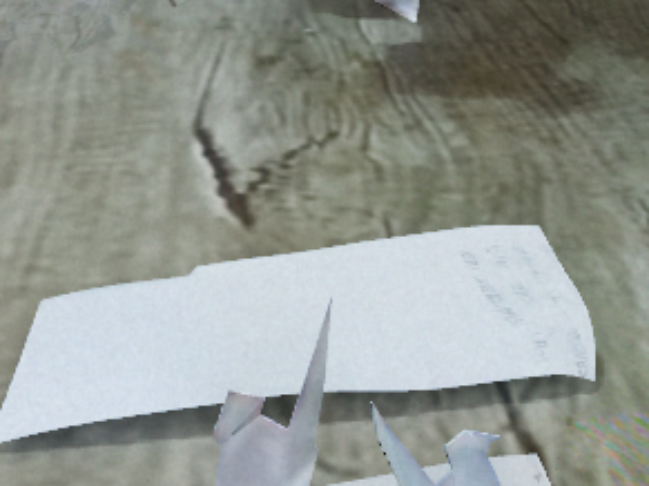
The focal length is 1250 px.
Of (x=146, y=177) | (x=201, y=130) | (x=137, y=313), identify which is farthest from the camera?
(x=201, y=130)

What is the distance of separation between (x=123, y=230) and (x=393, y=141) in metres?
0.10

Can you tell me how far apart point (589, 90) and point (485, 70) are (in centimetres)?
4.4

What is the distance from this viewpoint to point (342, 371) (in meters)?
0.31

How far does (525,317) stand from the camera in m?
0.33

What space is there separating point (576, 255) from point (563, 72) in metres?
0.14

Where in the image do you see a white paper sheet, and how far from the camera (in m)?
[83, 364], 0.325 m

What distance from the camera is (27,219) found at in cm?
41.3

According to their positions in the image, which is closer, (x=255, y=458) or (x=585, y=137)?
(x=255, y=458)

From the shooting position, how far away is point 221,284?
13.92 inches

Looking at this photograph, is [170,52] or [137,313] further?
[170,52]

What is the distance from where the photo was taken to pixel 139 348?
1.077ft

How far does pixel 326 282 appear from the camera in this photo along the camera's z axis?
0.35 m

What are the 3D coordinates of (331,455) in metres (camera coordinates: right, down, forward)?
(0.001, 0.051, 0.298)

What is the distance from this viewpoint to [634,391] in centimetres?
31.3

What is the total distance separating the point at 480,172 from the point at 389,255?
0.07 m

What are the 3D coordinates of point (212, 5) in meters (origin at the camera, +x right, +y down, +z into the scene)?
(-0.053, -0.112, 0.588)

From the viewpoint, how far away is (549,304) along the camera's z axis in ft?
1.09
